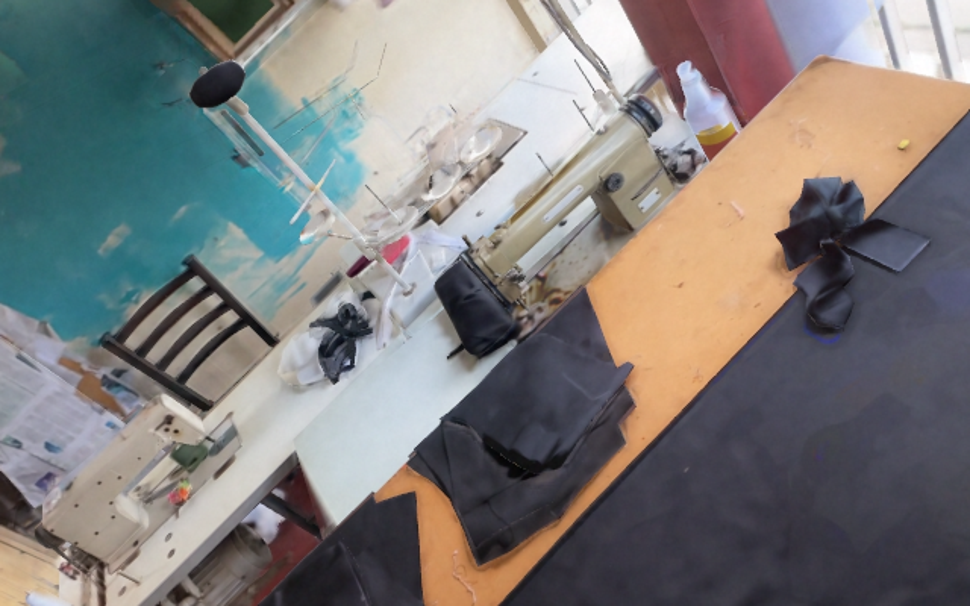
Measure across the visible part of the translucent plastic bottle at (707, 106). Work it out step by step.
Real size ~ 8.4 cm
Opposite edges: (685, 117), (726, 97)
Apparent size = sqrt((726 - 685)**2 + (117 - 97)**2) = 46 px
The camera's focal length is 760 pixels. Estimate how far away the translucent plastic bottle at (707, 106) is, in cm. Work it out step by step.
Distance from the camera = focal length * real size / apparent size = 760 * 8.4 / 46 = 138.8 cm
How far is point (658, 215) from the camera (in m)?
1.350
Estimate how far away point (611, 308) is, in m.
1.277
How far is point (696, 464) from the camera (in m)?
1.012
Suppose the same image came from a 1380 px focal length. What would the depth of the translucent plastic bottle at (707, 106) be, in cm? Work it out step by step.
Distance from the camera = focal length * real size / apparent size = 1380 * 8.4 / 46 = 252.0 cm
